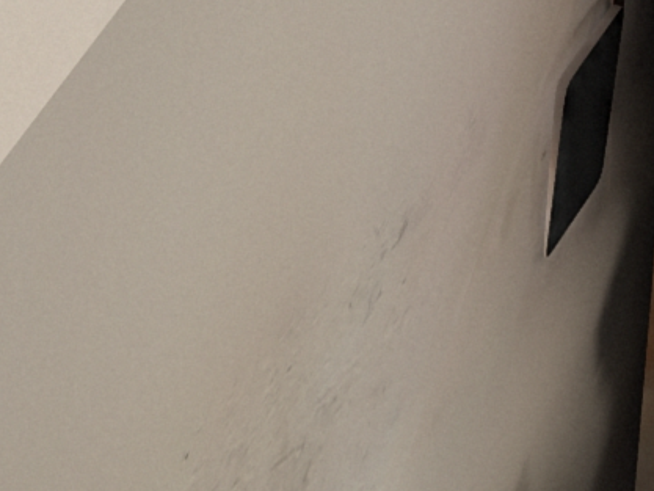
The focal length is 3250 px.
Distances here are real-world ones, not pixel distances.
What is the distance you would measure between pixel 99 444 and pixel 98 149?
0.133 m

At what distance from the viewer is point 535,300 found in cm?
158.5

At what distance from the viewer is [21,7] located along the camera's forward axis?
3.189 feet

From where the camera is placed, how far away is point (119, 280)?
3.642ft

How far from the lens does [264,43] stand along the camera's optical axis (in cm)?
115.4

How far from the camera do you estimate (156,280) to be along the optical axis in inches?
44.84

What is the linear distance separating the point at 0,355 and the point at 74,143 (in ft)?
0.235

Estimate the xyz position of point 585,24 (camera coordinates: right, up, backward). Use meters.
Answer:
(0.120, 0.102, -1.502)

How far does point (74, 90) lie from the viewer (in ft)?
3.364

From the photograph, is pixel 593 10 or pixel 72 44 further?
pixel 593 10

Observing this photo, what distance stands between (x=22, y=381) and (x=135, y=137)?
0.293 feet

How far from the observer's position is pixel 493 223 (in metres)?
1.478

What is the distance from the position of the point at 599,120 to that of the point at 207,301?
1.393 ft

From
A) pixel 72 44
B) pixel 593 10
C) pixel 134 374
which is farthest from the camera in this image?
pixel 593 10

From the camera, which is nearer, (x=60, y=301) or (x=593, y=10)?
(x=60, y=301)

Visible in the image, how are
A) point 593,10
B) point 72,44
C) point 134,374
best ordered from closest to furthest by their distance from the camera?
point 72,44 < point 134,374 < point 593,10

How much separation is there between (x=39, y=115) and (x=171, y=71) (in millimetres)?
90

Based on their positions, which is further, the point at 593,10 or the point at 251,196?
the point at 593,10

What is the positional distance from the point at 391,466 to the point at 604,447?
37.4 cm

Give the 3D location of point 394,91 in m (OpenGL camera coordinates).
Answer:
(0.027, 0.061, -1.296)

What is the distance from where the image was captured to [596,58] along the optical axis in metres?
1.521

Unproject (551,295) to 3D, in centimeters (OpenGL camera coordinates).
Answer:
(11.1, -2.5, -160.8)

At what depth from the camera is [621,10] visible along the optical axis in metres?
1.530
